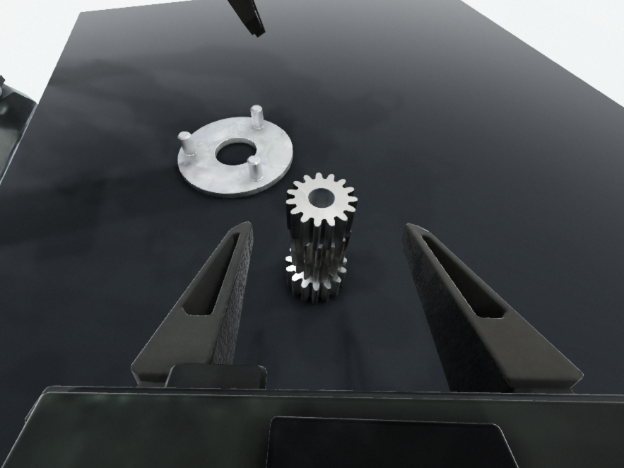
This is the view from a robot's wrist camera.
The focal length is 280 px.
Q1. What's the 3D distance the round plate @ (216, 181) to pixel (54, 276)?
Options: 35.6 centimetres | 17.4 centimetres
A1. 17.4 centimetres

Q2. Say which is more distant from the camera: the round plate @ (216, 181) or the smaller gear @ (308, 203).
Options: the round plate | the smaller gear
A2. the round plate

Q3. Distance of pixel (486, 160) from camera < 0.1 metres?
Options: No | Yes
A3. No

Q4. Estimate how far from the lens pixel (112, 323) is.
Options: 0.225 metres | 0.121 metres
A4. 0.225 metres

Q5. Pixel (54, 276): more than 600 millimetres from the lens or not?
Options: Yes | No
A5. No

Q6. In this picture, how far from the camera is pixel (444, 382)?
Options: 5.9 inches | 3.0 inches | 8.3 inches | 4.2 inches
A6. 8.3 inches

